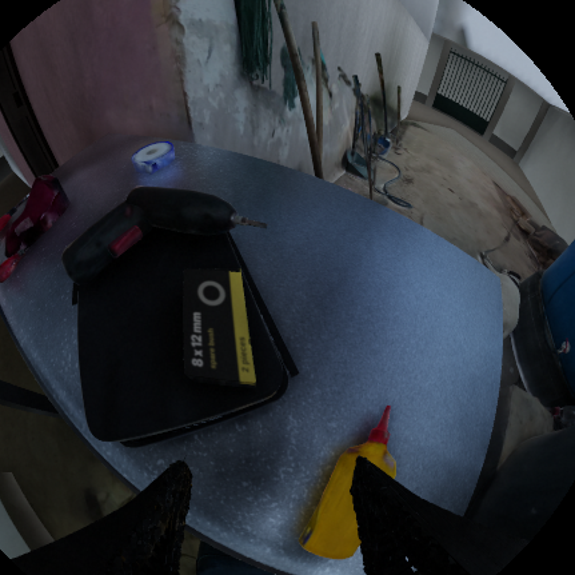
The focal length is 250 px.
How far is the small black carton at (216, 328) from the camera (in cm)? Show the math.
Actual size ≈ 4.5 cm
Edge pixels: (182, 330), (247, 327)
Size in the image = √((247 - 182)² + (330 - 327)²) = 65 px
Distance from the camera = focal length · actual size / size in the image = 250 · 4.5 / 65 = 17.3 cm
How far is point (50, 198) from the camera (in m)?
0.32
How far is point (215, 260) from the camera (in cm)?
22.7
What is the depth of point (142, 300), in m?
0.21
